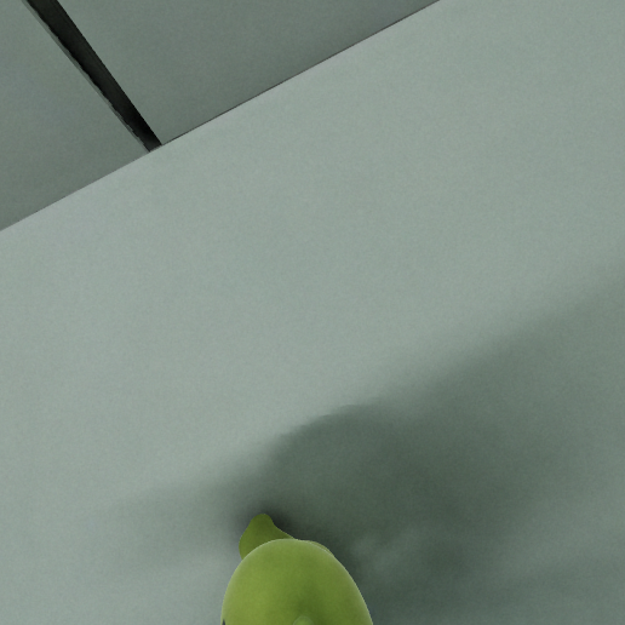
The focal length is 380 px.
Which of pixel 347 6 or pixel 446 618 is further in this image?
pixel 347 6

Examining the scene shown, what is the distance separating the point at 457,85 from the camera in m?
0.17

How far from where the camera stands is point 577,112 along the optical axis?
16.8 cm

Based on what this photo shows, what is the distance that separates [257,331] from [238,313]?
0.44 inches

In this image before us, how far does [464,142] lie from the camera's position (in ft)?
0.55

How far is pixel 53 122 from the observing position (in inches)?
5.48

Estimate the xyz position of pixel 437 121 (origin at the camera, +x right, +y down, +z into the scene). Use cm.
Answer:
(4.8, -7.4, 17.0)

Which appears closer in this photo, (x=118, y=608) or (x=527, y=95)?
(x=118, y=608)

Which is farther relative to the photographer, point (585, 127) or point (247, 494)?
point (585, 127)

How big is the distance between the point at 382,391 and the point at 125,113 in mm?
145

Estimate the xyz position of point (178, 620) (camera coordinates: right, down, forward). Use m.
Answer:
(-0.056, 0.128, 0.140)

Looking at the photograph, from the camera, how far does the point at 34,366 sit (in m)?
0.16

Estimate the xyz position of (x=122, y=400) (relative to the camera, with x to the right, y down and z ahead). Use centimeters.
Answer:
(-8.2, 3.8, 15.4)

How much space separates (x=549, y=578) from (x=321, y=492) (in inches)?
3.55

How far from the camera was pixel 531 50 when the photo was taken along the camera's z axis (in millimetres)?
173

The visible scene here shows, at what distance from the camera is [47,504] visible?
0.485 feet

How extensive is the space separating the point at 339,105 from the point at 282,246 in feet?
0.20

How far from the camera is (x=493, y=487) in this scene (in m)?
0.15

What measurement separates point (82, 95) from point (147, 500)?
0.15m

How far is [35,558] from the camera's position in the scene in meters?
0.14

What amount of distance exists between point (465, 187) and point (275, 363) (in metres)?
0.10
